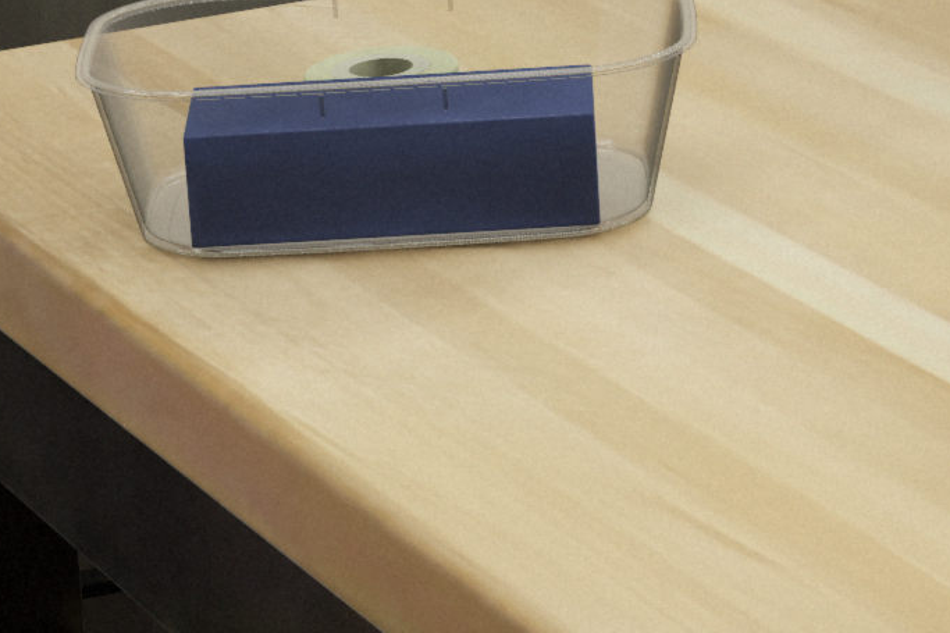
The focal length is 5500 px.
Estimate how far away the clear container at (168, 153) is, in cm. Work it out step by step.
True span ≈ 17.6 cm
Edges: (106, 130), (672, 97)
Span in the image = √((672 - 106)² + (130 - 97)²) = 567 px
Depth = focal length × true span / span in the image = 5500 × 17.6 / 567 = 170.7 cm
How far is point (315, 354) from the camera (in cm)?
162.1
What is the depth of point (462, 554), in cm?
144.5
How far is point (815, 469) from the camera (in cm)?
149.1
